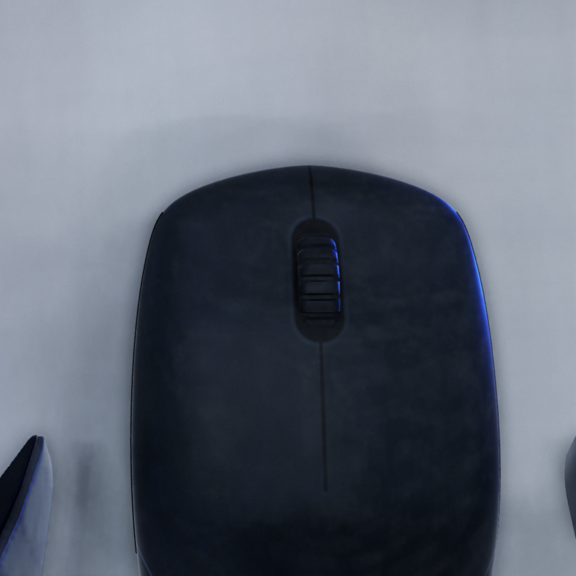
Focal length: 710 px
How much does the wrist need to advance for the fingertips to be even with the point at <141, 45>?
Around 64 millimeters forward.
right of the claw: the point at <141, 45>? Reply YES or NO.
NO.
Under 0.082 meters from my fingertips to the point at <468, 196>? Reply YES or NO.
YES.
